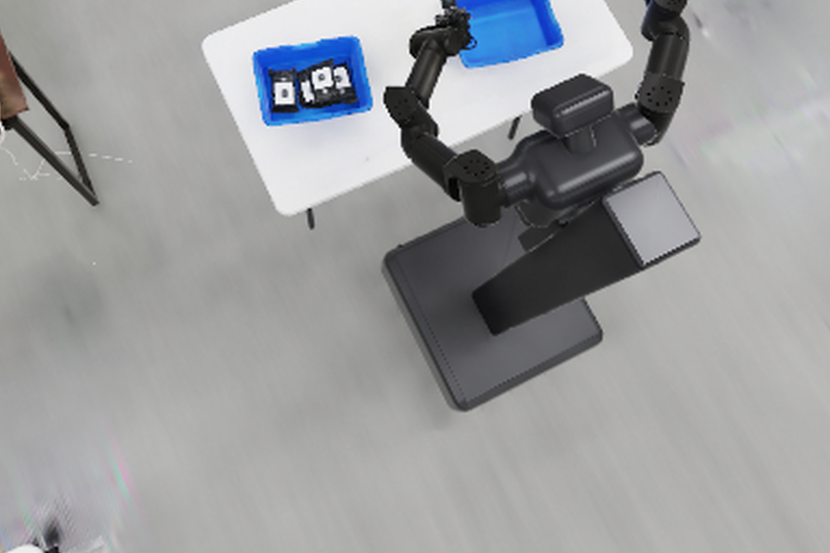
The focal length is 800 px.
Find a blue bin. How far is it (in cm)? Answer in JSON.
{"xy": [289, 59], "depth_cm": 234.4}
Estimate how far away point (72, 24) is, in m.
3.176
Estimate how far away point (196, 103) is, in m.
3.115
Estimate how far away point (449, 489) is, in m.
2.782
